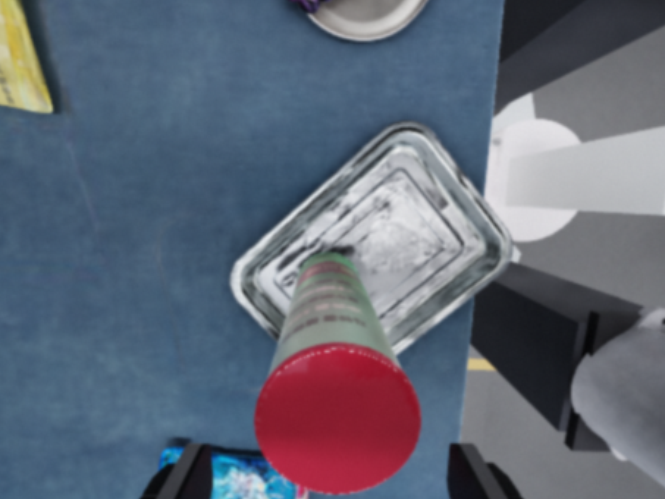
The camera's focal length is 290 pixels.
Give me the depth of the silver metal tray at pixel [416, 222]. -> Roughly 308 mm.
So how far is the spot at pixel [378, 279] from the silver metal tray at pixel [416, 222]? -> Just about 72 mm.
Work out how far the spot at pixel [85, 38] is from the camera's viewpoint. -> That's 268 mm.
